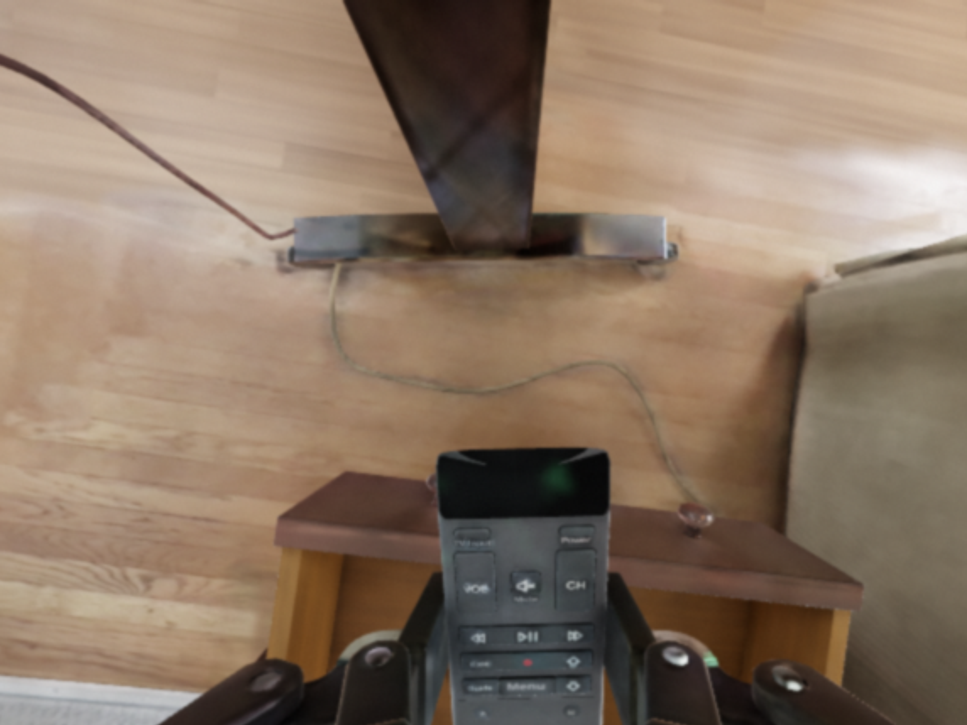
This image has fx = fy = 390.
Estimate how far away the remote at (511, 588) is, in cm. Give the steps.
Actual size ≈ 4.2 cm
Opposite edges: (445, 588), (606, 588)
Size in pixels = 606 - 445 = 161 px
Distance from the camera = focal length * actual size / size in pixels = 390 * 4.2 / 161 = 10.2 cm
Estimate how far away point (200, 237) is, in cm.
72.9
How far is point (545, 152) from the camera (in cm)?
76.4
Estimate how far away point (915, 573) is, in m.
0.51
